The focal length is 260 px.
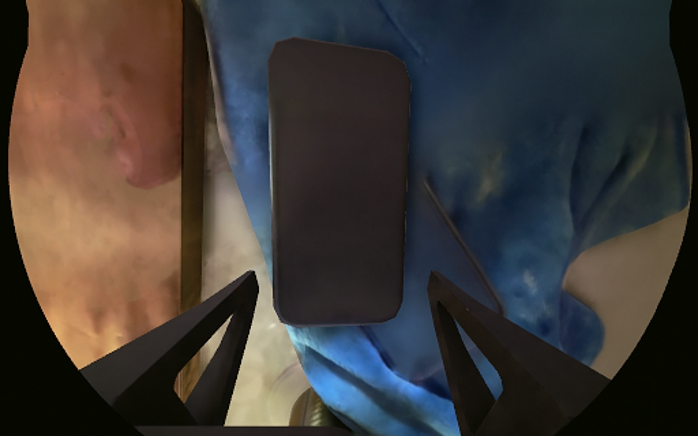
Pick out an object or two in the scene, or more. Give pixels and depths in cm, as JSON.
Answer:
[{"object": "black phone", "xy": [340, 177], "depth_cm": 14.1}]

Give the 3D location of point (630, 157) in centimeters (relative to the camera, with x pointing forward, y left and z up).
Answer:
(15.5, -17.1, 3.7)

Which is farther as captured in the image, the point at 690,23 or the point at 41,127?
the point at 41,127

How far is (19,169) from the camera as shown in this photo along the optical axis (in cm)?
14.5

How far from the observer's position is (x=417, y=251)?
0.524ft

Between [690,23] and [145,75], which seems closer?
[690,23]

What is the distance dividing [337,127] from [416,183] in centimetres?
5.9

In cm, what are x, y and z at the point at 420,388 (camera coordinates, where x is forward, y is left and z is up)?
(15.9, -4.5, -10.6)

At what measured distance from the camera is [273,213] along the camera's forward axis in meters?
0.14

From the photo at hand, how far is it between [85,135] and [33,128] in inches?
1.10

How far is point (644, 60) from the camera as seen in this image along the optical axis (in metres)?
0.15

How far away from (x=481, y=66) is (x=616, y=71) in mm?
76

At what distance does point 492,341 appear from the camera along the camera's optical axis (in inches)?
3.03

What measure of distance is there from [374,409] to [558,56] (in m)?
0.23

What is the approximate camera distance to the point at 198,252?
174mm

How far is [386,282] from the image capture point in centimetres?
15.1

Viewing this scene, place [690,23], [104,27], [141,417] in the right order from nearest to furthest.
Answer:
[690,23] < [141,417] < [104,27]

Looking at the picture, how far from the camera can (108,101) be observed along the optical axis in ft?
0.46
